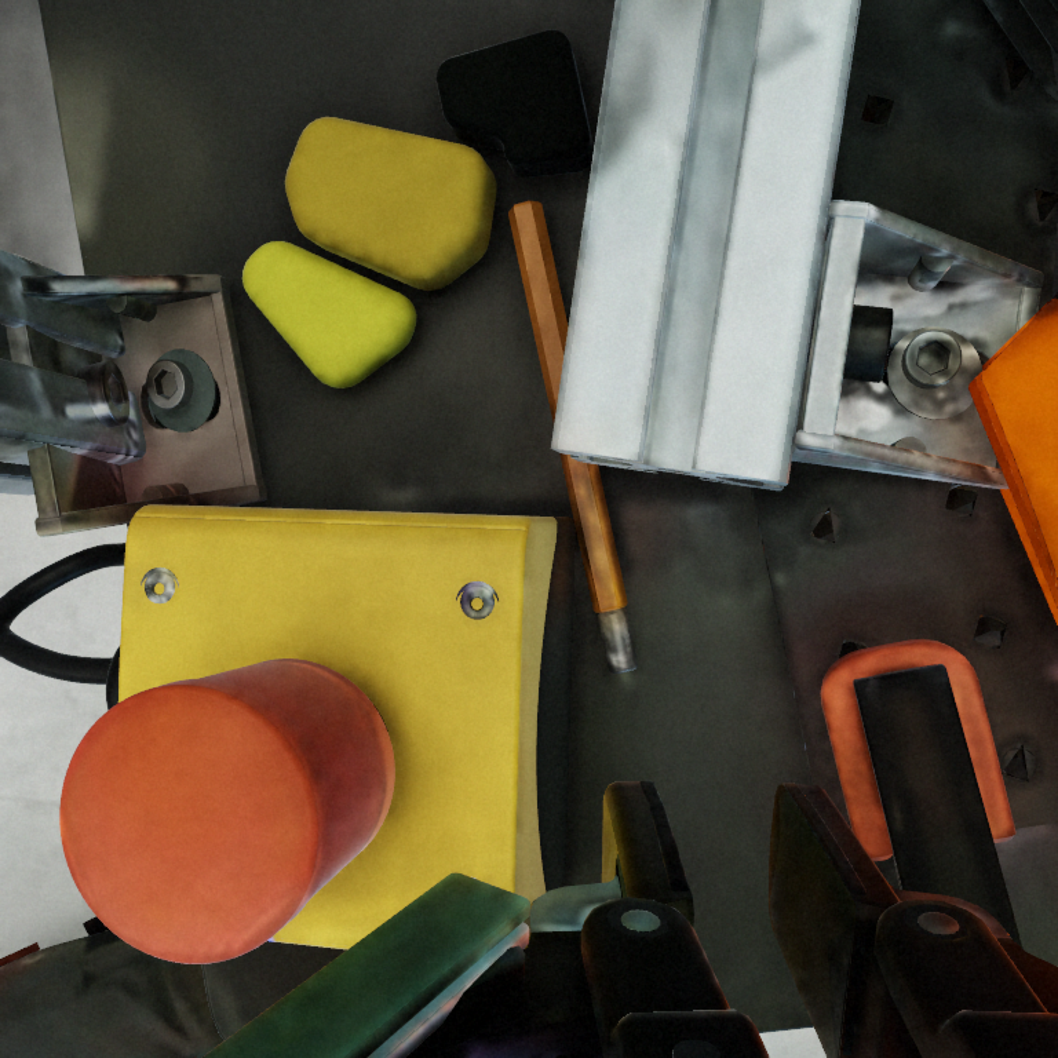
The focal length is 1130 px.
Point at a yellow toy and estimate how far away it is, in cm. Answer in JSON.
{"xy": [302, 287], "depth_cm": 23.9}
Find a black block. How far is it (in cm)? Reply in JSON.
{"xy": [521, 91], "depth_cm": 22.7}
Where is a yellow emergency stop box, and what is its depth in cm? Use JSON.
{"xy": [434, 695], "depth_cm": 18.5}
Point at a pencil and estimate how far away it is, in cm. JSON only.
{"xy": [620, 653], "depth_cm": 23.1}
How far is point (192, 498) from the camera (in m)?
0.234
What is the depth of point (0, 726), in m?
1.102
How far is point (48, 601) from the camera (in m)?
1.091
